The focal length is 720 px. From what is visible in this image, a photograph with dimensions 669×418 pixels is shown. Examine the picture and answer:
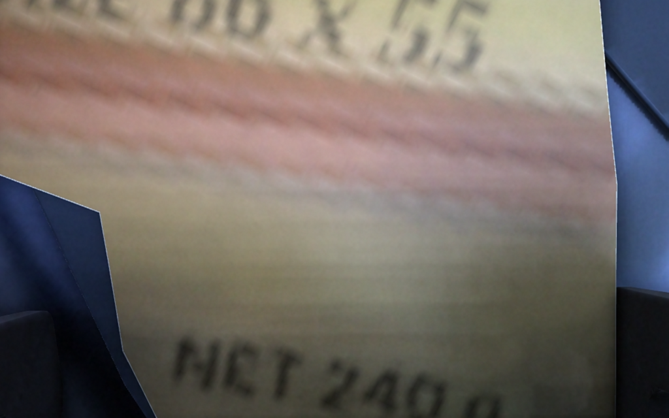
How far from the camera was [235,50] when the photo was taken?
86 mm

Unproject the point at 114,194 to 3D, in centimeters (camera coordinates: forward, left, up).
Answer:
(8.7, 2.6, 0.2)

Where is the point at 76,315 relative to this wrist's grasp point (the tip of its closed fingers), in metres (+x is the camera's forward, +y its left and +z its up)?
(0.001, 0.033, 0.004)

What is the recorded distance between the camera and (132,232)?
87 millimetres

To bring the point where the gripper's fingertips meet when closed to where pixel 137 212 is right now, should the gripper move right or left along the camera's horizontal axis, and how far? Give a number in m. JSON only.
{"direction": "left", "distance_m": 0.023}

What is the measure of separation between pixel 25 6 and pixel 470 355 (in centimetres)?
6.7

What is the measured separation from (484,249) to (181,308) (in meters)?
0.037

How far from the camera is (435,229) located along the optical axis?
0.087 meters

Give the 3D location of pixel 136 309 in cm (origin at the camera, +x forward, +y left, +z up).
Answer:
(8.8, 2.4, -1.2)

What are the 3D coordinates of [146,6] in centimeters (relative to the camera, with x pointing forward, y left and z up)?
(8.6, 2.2, 2.4)

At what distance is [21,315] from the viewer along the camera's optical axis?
0.084m

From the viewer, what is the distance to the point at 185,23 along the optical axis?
86 millimetres

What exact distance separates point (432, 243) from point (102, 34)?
46mm

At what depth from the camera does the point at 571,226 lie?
8.6cm

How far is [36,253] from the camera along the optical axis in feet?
0.308

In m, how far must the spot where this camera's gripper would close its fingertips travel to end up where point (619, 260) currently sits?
0.039

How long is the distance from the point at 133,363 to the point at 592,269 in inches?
2.22

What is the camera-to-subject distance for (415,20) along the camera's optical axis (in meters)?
0.085

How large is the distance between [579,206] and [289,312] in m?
0.037

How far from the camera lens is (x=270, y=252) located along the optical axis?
0.087 metres
